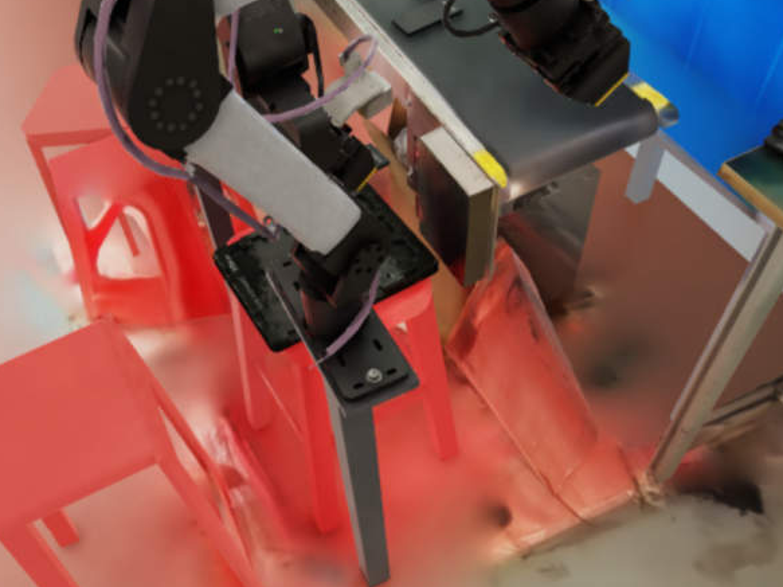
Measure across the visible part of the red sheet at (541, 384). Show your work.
Physical span: about 37.5 cm
Endpoints: (472, 291), (590, 450)
Apparent span = sqrt((590 - 472)^2 + (450 - 291)^2) = 198 px
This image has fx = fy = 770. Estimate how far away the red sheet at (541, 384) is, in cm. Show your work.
Distance from the camera = focal length * physical span / apparent span = 770 * 37.5 / 198 = 145.8 cm
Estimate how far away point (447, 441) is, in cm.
149.1
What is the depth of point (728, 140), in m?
1.05
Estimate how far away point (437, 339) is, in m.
1.25
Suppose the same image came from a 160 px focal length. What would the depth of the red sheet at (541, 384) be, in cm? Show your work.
Distance from the camera = focal length * physical span / apparent span = 160 * 37.5 / 198 = 30.3 cm
